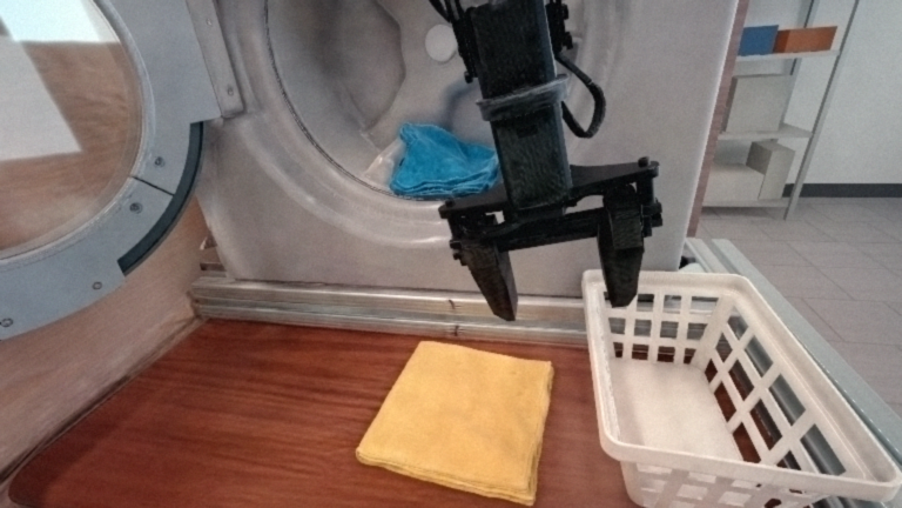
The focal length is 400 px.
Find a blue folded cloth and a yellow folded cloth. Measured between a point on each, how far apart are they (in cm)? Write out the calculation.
Blue folded cloth: pixel (476, 165), depth: about 36.3 cm
Yellow folded cloth: pixel (437, 396), depth: about 26.4 cm
Gap across the image: about 17.9 cm
Depth gap = 36.3 - 26.4 = 9.9 cm
Distance = sqrt(gap across the image^2 + depth gap^2) = sqrt(17.9^2 + 9.9^2) = 20.5 cm
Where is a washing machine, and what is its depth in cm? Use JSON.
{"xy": [264, 225], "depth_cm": 32.7}
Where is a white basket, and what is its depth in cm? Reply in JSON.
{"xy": [690, 449], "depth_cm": 22.3}
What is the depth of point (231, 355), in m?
0.326
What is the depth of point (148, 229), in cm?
25.5
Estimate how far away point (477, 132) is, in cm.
38.0
